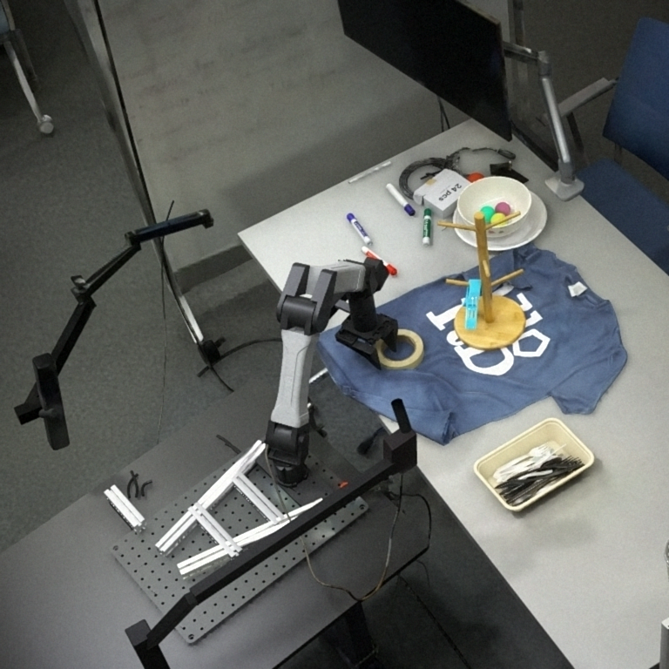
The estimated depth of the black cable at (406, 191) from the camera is 3.49 m.
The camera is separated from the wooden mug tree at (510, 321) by 3.13 m.
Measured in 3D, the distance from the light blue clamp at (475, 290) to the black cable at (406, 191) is 0.53 m.
